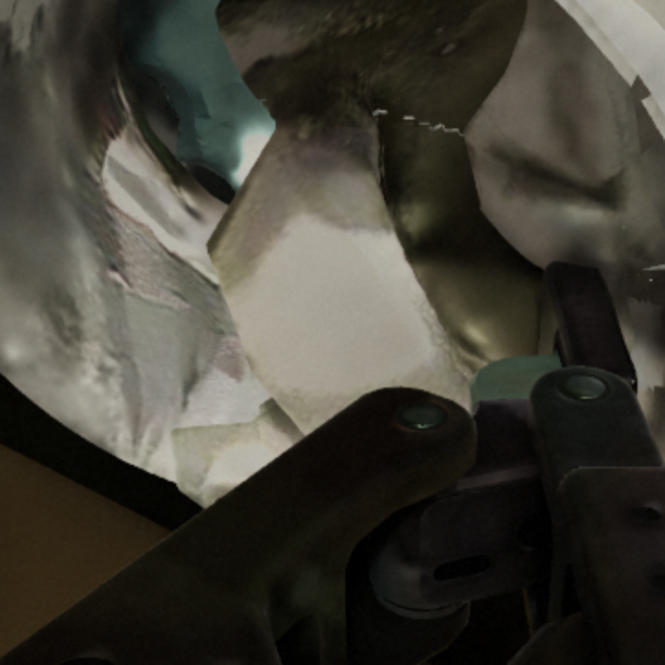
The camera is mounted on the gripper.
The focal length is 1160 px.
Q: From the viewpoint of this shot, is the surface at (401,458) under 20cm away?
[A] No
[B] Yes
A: [B] Yes
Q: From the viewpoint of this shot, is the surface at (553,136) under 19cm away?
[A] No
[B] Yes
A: [B] Yes
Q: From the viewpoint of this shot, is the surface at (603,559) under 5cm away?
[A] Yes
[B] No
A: [B] No
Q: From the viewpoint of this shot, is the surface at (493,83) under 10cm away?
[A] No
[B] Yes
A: [A] No
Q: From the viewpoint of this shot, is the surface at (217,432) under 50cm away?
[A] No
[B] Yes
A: [B] Yes
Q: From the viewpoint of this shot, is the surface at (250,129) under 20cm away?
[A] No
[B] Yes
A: [A] No
